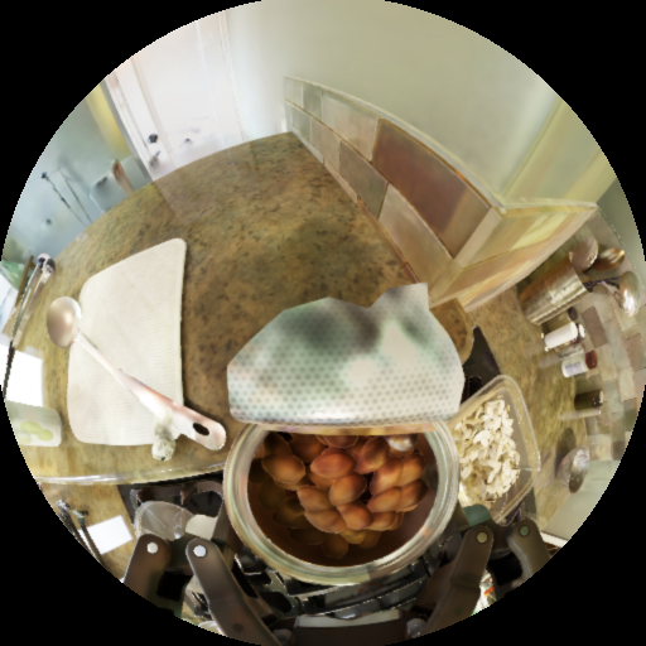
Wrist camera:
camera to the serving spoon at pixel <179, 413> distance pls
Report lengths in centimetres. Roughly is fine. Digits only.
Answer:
14
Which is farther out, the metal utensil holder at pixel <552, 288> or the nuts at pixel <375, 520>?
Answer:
metal utensil holder
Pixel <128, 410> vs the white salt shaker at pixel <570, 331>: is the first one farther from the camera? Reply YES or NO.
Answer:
NO
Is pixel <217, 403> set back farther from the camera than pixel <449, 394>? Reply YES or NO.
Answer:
YES
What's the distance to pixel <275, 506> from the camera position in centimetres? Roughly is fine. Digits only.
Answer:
7
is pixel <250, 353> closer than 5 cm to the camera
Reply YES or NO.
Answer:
NO
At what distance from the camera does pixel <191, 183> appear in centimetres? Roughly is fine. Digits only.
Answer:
26
